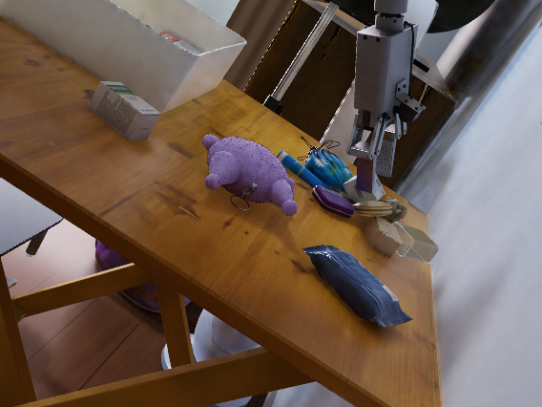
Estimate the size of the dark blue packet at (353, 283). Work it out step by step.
Physical size ≈ 11.6 cm
Edge pixels: (315, 245), (395, 325)
Size in pixels = √((395 - 315)² + (325 - 245)²) = 113 px
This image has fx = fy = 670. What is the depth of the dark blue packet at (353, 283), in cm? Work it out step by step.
Distance = focal length × physical size / size in pixels = 670 × 11.6 / 113 = 68.8 cm
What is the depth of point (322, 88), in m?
1.65
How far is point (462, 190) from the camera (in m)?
1.04
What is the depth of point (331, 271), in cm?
66.1
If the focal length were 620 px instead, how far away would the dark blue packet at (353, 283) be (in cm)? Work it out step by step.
Distance = focal length × physical size / size in pixels = 620 × 11.6 / 113 = 63.6 cm
